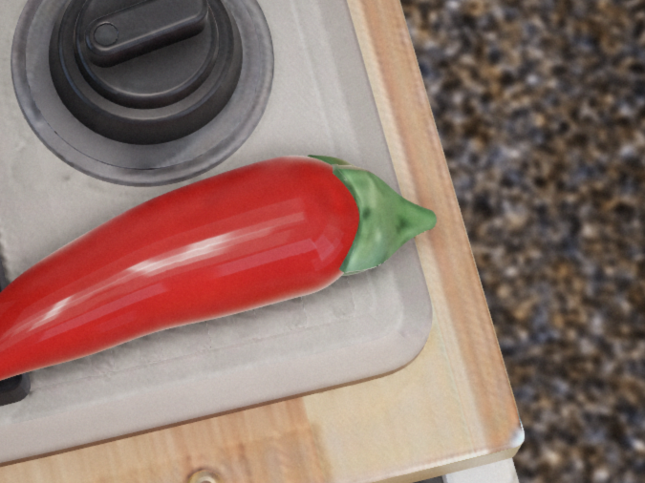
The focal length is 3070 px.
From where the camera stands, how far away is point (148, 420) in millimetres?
569

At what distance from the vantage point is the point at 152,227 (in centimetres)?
55.0

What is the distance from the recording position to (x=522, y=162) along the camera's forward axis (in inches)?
45.53

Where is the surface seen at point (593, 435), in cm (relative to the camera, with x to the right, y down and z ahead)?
(10.0, 7.2, 112.8)

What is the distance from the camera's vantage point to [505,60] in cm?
116.8

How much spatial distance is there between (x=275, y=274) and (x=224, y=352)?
0.078 ft

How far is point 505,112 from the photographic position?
3.812 ft

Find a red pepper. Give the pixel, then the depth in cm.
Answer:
(205, 223), 54.9 cm

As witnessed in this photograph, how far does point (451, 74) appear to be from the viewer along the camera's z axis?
1165 millimetres

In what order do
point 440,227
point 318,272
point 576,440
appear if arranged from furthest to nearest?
point 576,440 > point 440,227 > point 318,272

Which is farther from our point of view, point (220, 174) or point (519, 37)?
point (519, 37)

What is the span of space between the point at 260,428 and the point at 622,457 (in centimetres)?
56.4

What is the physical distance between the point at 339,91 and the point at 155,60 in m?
0.04

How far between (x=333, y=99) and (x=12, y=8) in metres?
0.06

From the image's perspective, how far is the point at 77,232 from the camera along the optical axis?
0.57 m

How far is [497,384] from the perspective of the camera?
582 millimetres

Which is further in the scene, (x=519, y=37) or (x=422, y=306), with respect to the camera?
(x=519, y=37)

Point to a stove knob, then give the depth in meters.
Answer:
[143,86], 0.567 meters

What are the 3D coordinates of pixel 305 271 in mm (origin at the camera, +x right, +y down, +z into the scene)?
(-3, 5, 554)
